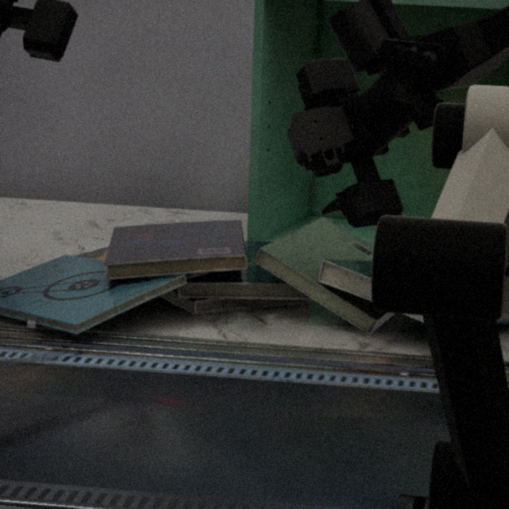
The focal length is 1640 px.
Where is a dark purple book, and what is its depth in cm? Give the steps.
Location: (151, 251)
Endpoints: (106, 253), (244, 243)
Apparent size = √((244 - 106)² + (253 - 243)²) = 138 px
Actual size ≈ 15.2 cm
Distance = focal length · actual size / apparent size = 1640 · 15.2 / 138 = 180.6 cm
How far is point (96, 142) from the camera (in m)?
2.448
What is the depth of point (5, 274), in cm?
197.3
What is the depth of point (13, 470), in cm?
129.7
